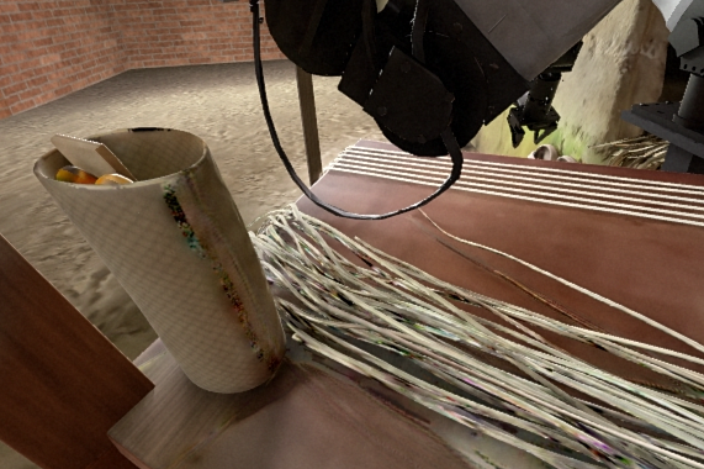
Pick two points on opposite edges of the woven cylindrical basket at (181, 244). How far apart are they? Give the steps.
Real span ~ 15.4 cm
Edge pixels: (100, 132), (278, 367)
Apparent span = sqrt((278 - 100)**2 + (367 - 132)**2) = 295 px
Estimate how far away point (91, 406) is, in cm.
21.7
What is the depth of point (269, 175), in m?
1.68
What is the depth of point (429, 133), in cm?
17.7
